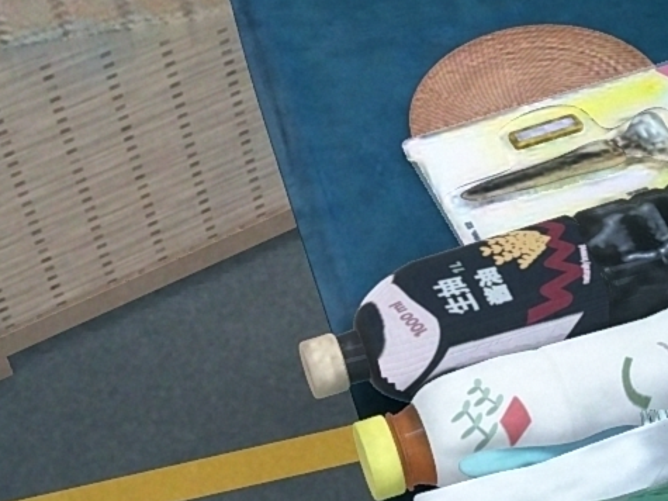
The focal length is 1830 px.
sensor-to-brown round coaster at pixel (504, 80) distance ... 114.4 cm
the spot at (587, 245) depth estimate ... 96.4 cm
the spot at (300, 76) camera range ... 117.5 cm
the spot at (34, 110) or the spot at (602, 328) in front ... The spot at (602, 328)
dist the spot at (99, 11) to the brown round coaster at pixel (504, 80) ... 73.6 cm
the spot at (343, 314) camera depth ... 103.9 cm
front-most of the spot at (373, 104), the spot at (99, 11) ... The spot at (373, 104)
